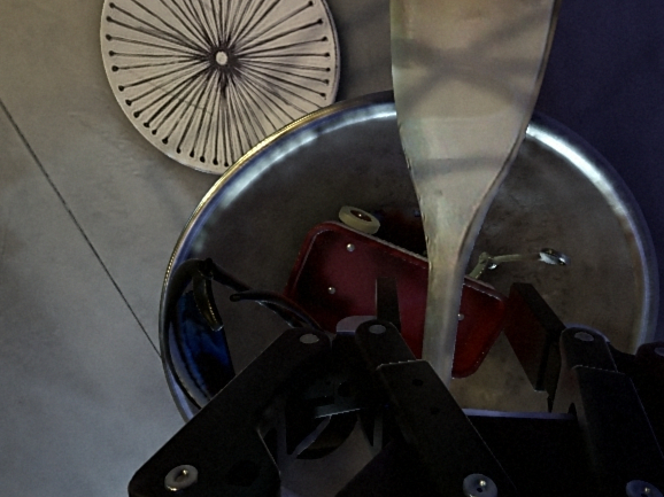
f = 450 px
How much farther away does point (5, 259) sit than point (600, 245)? (Unit: meters) Tell me briefly.
By about 0.064 metres.
Give me the range from the camera to point (395, 317). (Unit: meters) Answer in a sentence.
The depth is 0.132 metres.
Point (404, 389) — depth? (Unit: meters) Tell me briefly.
0.089 metres, roughly.
how far away is point (600, 245) from point (107, 103)
(Unit: meters) Tell me briefly.
About 0.232 metres.
how far apart point (395, 317) and point (5, 259)
(Unit: meters) Tell me briefly.
About 0.220 metres, straight-line.
From this vantage point, how far off is point (610, 467)? (Unit: meters) Answer in a sentence.
Point (610, 467) sits about 0.069 metres away.
Depth to point (306, 486), please. (Unit: meters) Answer in a sentence.
Its depth is about 0.212 metres.
At what distance from the camera does point (107, 103) appear? (Unit: meters) Tell me briefly.
0.220 metres.
